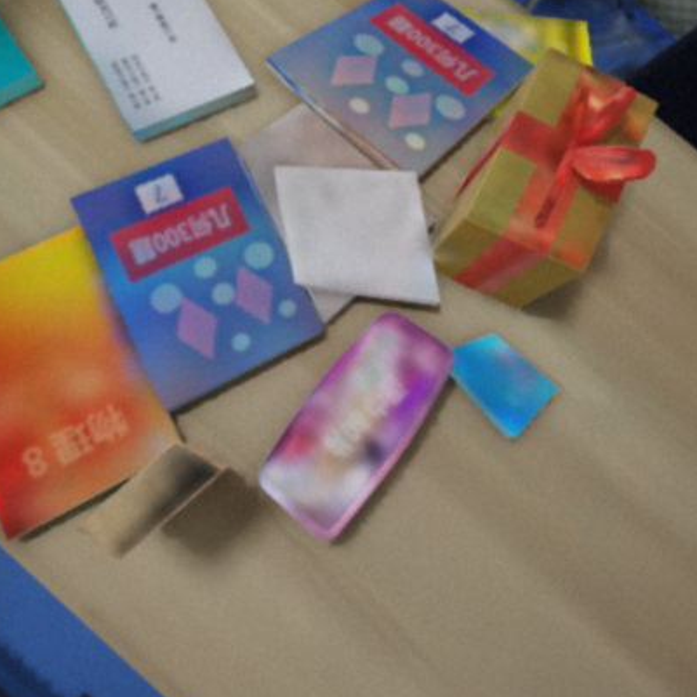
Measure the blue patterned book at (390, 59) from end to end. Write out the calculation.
True size ≈ 19.4 cm
Endpoints: (338, 16), (472, 127)
Size in pixels = √((472 − 338)² + (127 − 16)²) = 174 px
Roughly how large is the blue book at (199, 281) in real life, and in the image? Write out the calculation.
True size ≈ 22.6 cm
Endpoints: (143, 168), (245, 371)
Size in pixels = √((245 − 143)² + (371 − 168)²) = 227 px
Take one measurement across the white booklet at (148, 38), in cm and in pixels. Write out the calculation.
True size ≈ 13.9 cm
Endpoints: (95, 68), (208, 6)
Size in pixels = √((208 − 95)² + (68 − 6)²) = 129 px
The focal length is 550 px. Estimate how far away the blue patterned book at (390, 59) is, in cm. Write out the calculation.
Distance = focal length × true size / size in pixels = 550 × 19.4 / 174 = 61.3 cm
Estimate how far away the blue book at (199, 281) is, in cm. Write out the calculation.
Distance = focal length × true size / size in pixels = 550 × 22.6 / 227 = 54.8 cm
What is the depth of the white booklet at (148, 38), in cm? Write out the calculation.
Distance = focal length × true size / size in pixels = 550 × 13.9 / 129 = 59.3 cm
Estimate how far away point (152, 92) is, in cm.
56.4
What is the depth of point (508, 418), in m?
0.541
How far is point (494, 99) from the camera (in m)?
0.614
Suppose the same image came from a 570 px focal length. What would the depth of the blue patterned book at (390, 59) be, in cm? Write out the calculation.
Distance = focal length × true size / size in pixels = 570 × 19.4 / 174 = 63.6 cm
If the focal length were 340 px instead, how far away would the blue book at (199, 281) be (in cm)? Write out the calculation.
Distance = focal length × true size / size in pixels = 340 × 22.6 / 227 = 33.9 cm
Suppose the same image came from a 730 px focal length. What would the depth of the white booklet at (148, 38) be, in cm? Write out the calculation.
Distance = focal length × true size / size in pixels = 730 × 13.9 / 129 = 78.7 cm
